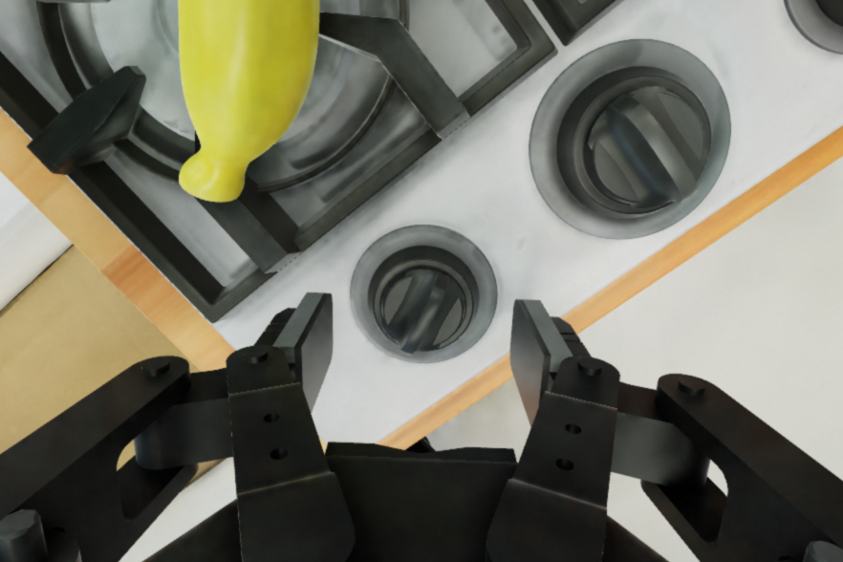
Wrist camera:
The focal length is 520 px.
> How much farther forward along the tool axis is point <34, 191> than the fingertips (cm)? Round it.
roughly 4cm
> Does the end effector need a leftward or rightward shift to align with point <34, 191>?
left
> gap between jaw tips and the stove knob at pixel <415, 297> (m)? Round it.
roughly 0.01m
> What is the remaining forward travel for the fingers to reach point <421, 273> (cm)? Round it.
roughly 1cm
